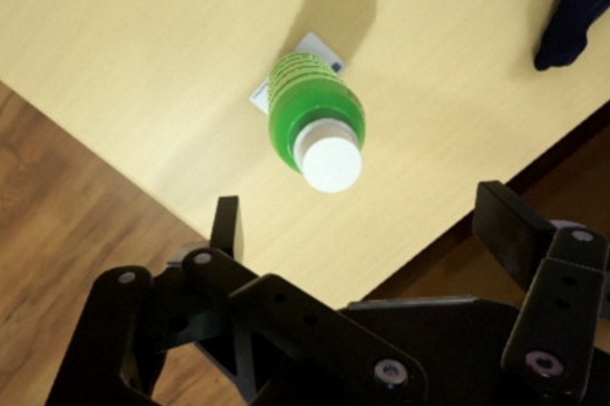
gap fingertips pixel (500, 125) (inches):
13.1
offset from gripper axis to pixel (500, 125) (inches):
right 8.0 / down 1.9
